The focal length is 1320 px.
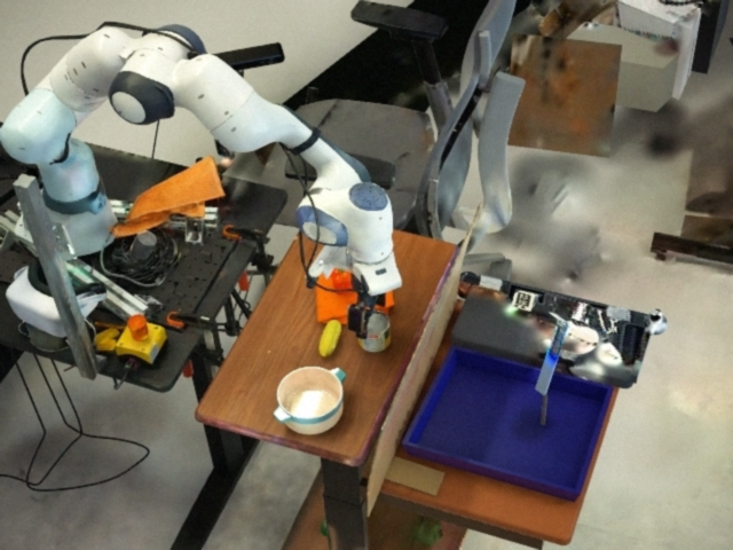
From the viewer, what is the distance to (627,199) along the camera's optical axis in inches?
157.20

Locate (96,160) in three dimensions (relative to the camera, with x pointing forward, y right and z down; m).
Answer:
(3.085, -0.630, -0.266)

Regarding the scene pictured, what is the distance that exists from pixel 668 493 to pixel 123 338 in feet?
4.782

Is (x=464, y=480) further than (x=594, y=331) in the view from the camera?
No

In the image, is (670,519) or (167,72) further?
(670,519)

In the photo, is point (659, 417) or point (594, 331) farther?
point (659, 417)

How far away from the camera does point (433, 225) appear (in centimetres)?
312.2

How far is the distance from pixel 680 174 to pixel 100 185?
6.635 feet

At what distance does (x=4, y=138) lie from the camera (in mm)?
2513

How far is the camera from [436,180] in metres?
3.026

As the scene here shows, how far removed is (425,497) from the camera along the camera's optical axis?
100.16 inches

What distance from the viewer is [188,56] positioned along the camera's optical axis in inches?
92.18

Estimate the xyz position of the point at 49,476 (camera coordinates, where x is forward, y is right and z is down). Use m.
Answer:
(3.369, -0.808, 0.513)

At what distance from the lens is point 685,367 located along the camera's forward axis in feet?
11.647

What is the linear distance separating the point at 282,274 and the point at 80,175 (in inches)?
18.27

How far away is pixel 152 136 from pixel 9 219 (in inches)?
55.06

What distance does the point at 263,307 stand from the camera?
273.3cm
